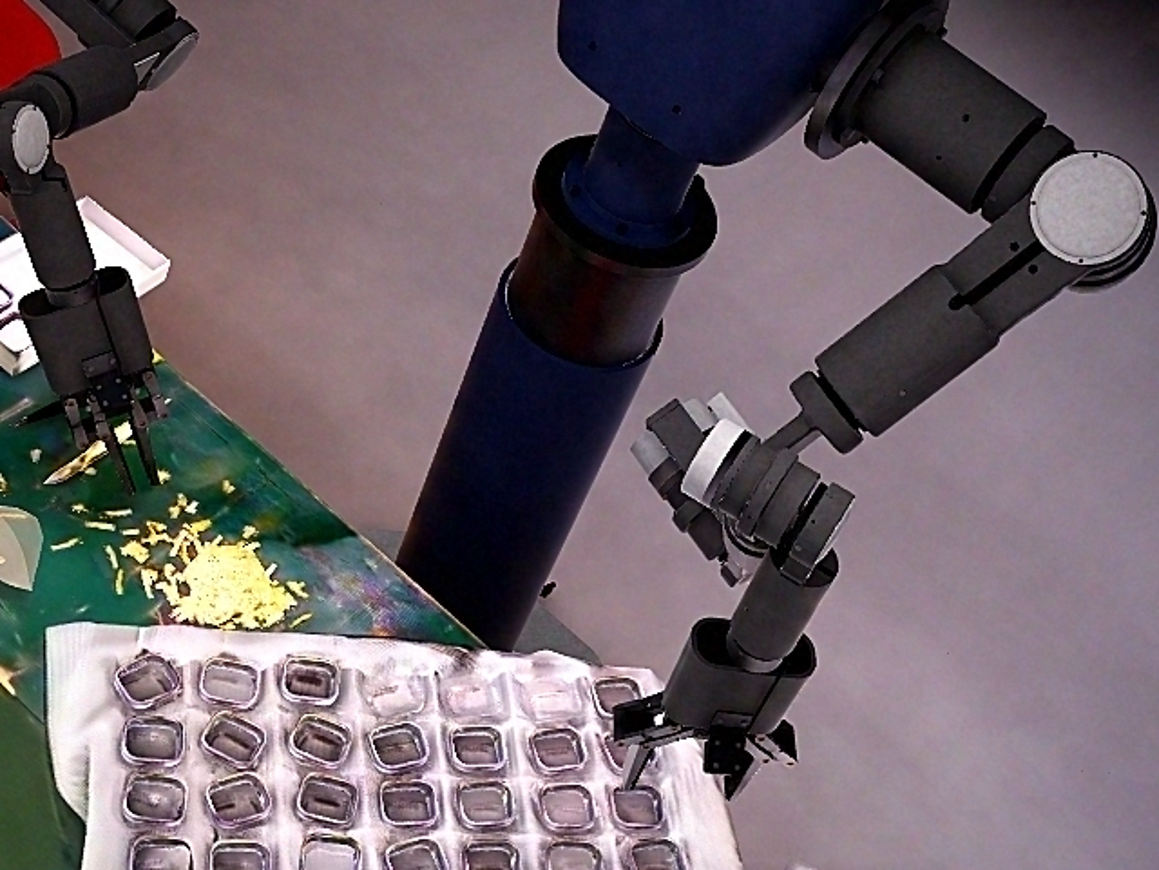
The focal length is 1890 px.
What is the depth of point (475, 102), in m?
3.394
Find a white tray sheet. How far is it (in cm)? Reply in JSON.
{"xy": [526, 689], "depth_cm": 168.6}
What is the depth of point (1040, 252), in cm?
149.5
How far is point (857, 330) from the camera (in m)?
1.507
